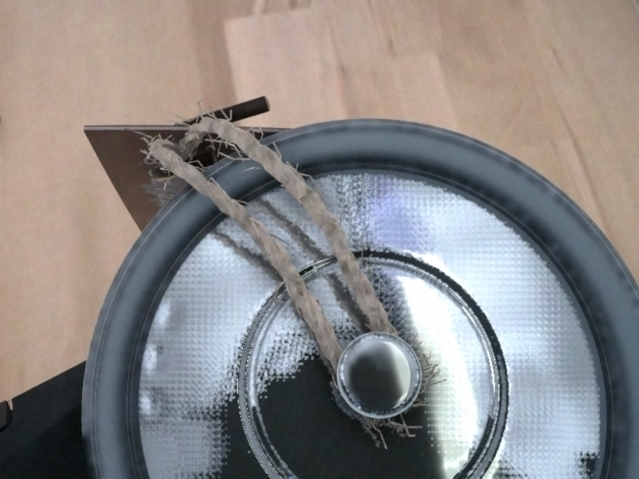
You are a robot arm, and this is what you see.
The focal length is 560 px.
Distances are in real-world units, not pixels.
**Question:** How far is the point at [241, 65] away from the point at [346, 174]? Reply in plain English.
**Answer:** Looks like 178 millimetres.

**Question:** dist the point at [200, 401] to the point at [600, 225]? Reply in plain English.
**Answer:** About 200 millimetres.

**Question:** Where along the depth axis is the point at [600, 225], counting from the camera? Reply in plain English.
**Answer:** About 227 millimetres from the camera.

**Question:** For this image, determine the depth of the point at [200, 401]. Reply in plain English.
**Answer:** It's about 78 millimetres away.

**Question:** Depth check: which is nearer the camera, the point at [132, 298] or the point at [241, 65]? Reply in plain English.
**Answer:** The point at [132, 298].

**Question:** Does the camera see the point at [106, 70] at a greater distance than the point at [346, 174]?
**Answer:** Yes.

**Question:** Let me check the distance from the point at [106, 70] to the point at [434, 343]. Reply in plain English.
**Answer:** About 221 millimetres apart.

